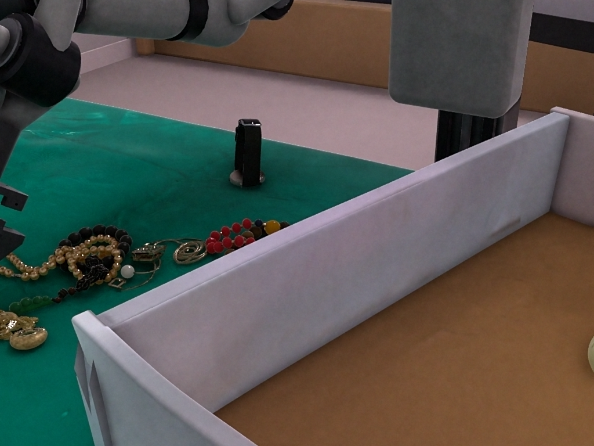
Operator: The black strap wristwatch @ 246,144 is how far from the camera, in metres? Number only.
Robot: 0.725
Operator: What's the camera's distance to the green pendant jewellery @ 37,302, in metres? Number only.
Robot: 0.557
Operator: which of the point at 484,107 and the metal pendant necklace @ 191,255 does the camera see from farther away
Robot: point at 484,107
Operator: I'm wondering how far the metal pendant necklace @ 191,255 is from the gold bead necklace @ 75,253. In metres, please. Number only.
Robot: 0.100
Operator: From the camera, how far is the gold jewellery @ 18,341, in metres? Number only.
Robot: 0.508
Operator: Distance of the gold bead necklace @ 75,253 from the lens, in metres? Number only.
Robot: 0.602
Operator: How far away from the viewer does the red bead bracelet @ 211,248 sit, in metres? Number only.
Robot: 0.624
Operator: Give me the range from the camera to the point at 460,215. In metres, please. Number only.
Robot: 0.567
